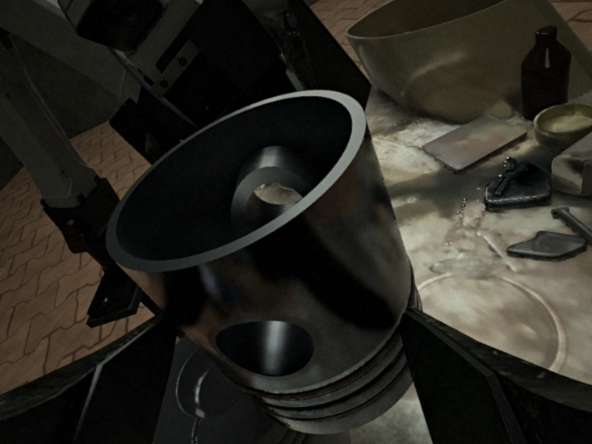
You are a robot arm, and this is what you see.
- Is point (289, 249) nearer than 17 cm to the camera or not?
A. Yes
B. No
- A.
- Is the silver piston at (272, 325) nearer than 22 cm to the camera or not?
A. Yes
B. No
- A.
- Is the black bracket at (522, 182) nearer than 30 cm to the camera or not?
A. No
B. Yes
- A.
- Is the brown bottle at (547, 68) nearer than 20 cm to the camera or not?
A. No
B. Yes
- A.
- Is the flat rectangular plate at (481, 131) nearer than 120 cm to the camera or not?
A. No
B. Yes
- B.
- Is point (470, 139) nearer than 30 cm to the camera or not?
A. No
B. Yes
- A.
